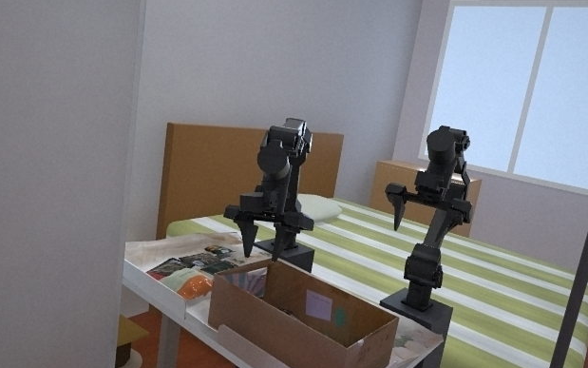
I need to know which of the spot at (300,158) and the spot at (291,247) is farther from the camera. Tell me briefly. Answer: That would be the spot at (291,247).
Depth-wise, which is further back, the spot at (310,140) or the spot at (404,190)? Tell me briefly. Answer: I think the spot at (310,140).
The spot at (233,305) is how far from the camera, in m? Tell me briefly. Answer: The spot at (233,305) sits about 0.814 metres away.
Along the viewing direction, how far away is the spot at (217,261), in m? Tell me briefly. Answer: The spot at (217,261) sits about 1.167 metres away.
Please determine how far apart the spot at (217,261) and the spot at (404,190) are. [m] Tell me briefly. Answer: That's roughly 0.528 metres.
